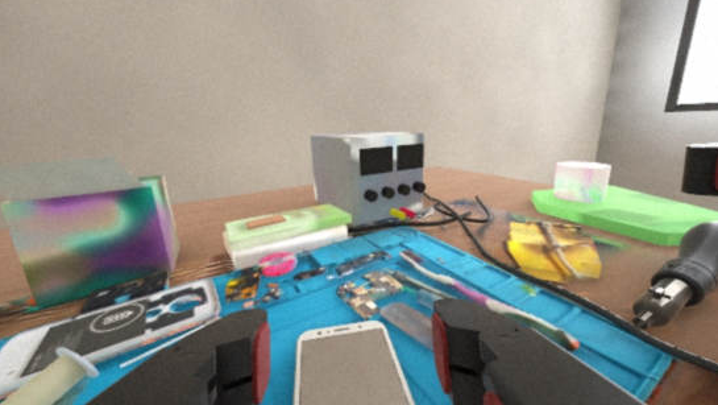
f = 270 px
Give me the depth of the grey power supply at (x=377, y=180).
471 millimeters
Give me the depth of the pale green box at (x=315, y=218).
409 millimeters
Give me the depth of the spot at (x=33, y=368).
199 millimeters
